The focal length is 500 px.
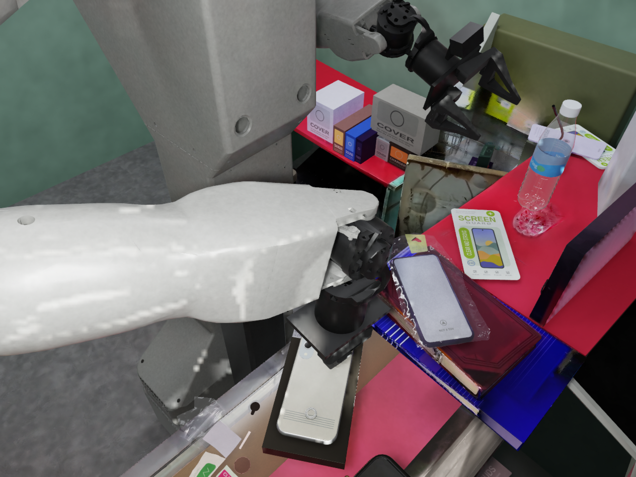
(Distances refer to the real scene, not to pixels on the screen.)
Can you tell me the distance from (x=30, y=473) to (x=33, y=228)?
65.46 inches

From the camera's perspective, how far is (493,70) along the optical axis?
75.6 centimetres

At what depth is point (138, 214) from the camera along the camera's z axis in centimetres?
37.0

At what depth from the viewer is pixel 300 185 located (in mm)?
450

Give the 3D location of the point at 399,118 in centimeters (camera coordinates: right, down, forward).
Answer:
(28.2, -41.6, 173.0)

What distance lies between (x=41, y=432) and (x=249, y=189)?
1702 mm

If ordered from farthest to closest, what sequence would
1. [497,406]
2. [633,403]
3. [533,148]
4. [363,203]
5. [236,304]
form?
[633,403] > [533,148] > [497,406] > [363,203] > [236,304]

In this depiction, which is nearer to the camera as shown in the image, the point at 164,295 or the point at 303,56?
the point at 164,295

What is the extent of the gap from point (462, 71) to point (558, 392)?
1.521 ft

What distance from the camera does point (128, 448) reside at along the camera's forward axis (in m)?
1.667

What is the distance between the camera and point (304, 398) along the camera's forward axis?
24.40 inches

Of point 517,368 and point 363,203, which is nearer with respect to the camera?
point 363,203

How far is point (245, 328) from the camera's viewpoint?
1.142 m

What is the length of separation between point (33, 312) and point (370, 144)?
1.624 m

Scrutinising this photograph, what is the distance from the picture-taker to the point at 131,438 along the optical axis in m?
1.690

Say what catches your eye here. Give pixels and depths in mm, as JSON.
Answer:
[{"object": "screen guard package", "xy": [491, 241], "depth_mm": 837}, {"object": "white cleaning wipe", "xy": [219, 438], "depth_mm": 608}, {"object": "clear water bottle", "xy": [544, 168], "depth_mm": 825}, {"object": "blue book", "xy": [546, 367], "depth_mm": 664}, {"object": "clear plastic wrapper", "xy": [203, 408], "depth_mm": 636}, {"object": "phone case", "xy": [418, 258], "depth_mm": 754}]

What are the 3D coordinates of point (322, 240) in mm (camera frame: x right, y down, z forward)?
(4, 1, 410)

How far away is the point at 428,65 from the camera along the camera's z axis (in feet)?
2.477
